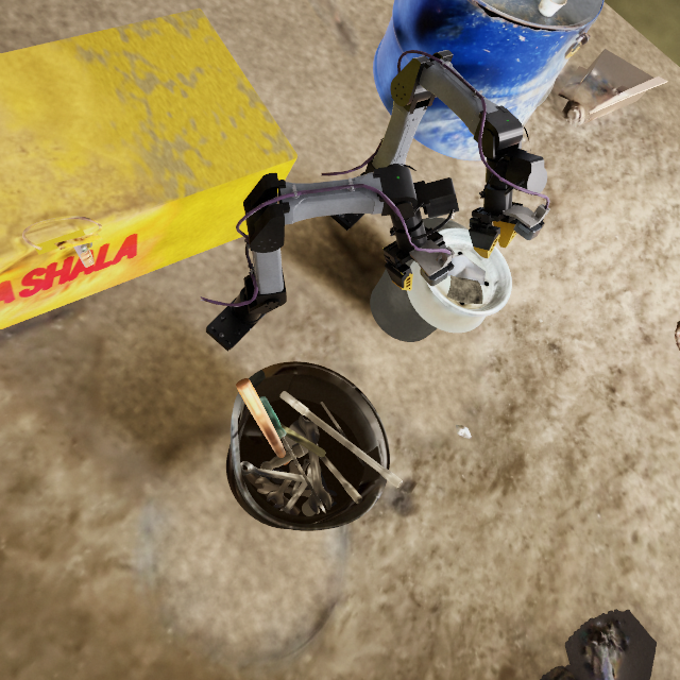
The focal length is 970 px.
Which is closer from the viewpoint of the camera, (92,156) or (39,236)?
(39,236)

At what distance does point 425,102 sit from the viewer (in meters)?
2.083

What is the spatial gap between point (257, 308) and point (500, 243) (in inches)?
20.81

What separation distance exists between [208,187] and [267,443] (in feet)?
1.716

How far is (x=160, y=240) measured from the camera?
1966mm

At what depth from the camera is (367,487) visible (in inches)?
75.25

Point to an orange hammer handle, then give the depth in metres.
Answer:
[268, 426], 1.872 metres

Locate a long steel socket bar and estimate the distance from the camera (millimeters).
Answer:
(285, 395), 1953 millimeters

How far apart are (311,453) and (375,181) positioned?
0.562 meters

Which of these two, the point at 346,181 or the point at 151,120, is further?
the point at 151,120

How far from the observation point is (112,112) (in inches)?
73.45

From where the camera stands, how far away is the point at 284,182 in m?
1.707

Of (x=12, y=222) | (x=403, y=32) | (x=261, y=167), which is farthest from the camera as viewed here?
(x=403, y=32)

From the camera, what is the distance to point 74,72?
1874mm

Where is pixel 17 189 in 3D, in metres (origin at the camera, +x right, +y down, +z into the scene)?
(-0.570, -0.266, 1.721)

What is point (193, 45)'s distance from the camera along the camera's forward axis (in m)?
2.012

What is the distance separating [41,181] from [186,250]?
0.410 metres

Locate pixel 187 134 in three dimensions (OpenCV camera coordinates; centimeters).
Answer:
(-29.9, -40.3, 190.7)

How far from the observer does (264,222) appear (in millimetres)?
1700
